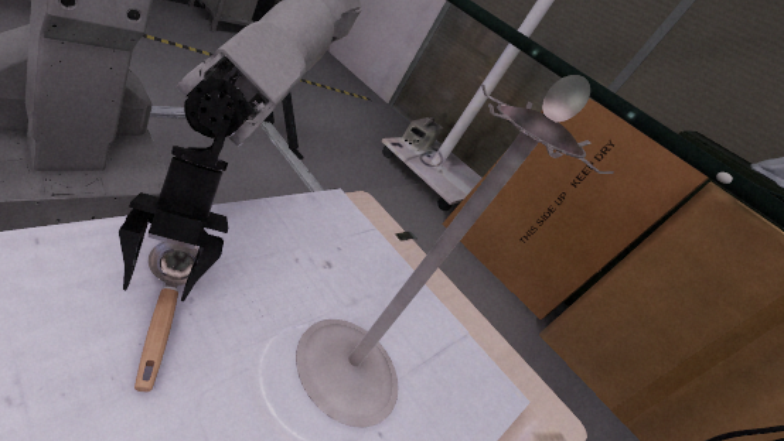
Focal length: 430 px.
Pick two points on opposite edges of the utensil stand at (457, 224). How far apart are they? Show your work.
Physical size ≈ 44.5 cm
Edge pixels: (305, 389), (590, 83)
Size in the image = √((590 - 305)² + (389 - 83)²) = 418 px
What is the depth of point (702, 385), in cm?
148.3
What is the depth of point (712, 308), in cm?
145.3
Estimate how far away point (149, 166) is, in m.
1.271
